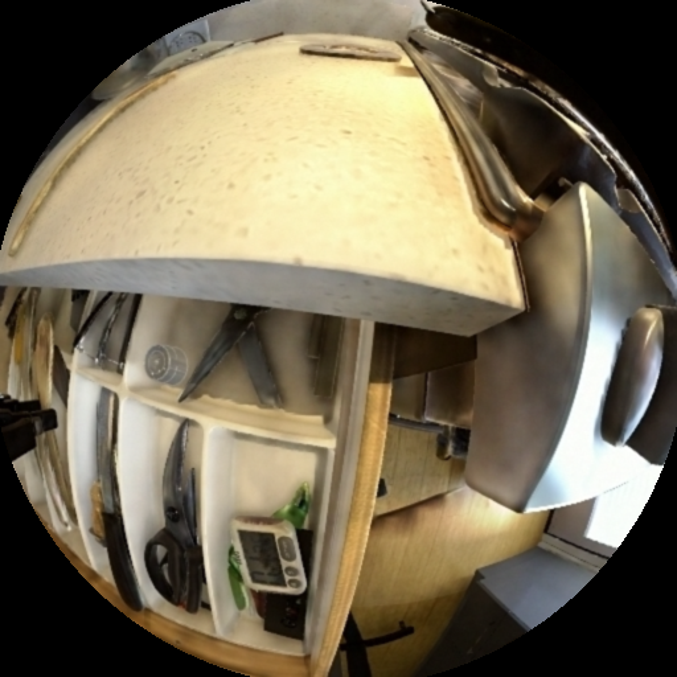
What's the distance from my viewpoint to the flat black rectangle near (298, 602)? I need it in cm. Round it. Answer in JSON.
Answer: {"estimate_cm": 13}
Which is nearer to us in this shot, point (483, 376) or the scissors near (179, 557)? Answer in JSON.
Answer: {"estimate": "point (483, 376)"}
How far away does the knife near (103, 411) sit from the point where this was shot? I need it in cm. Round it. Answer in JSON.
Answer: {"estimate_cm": 17}
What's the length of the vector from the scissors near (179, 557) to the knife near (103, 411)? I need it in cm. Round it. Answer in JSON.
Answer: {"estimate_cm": 17}
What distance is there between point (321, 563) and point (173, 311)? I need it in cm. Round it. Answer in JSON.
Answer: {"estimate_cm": 26}
